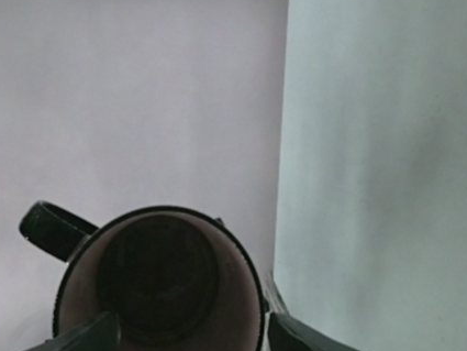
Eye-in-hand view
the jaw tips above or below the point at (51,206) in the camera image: below
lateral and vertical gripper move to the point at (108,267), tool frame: 5.6 centimetres to the left and 6.5 centimetres down
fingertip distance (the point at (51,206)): 10.4 centimetres
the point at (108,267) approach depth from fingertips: 8.2 centimetres
